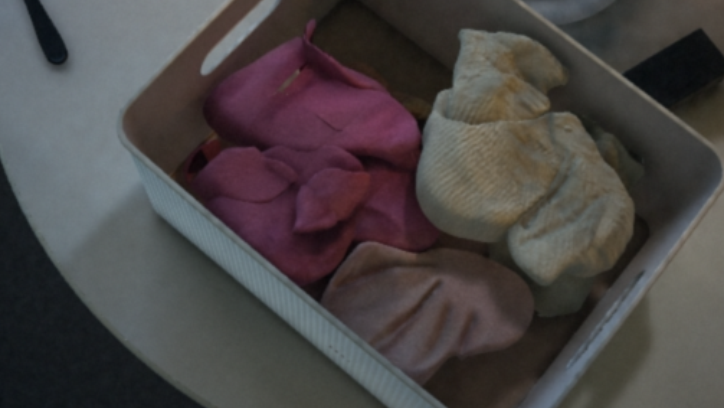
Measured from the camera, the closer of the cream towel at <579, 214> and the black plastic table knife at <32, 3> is the cream towel.
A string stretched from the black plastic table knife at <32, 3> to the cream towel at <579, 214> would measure 20.9 in.
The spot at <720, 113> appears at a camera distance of 42.3 in.
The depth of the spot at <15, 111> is 40.3 in.
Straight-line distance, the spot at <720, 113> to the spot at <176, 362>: 21.4 in.
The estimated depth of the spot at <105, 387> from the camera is 79.8 in.
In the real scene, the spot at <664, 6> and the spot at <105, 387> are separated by 50.5 in, point to point.
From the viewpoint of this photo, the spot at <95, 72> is 41.1 in away.
